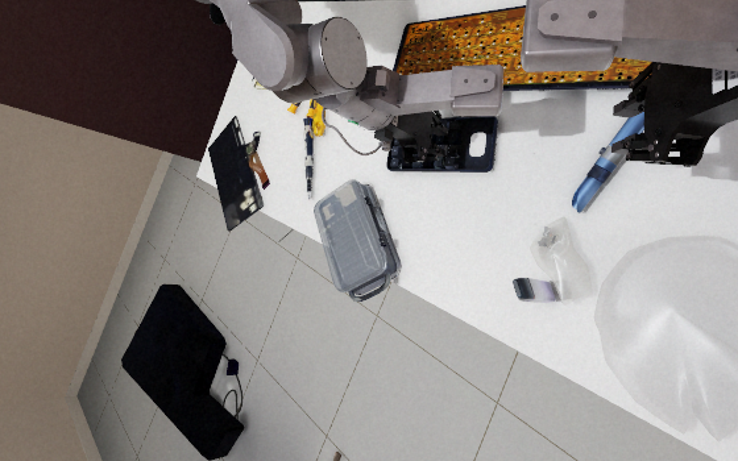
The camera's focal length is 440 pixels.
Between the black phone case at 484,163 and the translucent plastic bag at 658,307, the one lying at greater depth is the black phone case.
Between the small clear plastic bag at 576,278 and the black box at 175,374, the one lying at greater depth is the black box.
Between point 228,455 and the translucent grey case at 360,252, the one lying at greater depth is point 228,455.
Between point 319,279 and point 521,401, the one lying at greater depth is point 319,279.
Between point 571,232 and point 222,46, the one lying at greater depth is point 222,46.
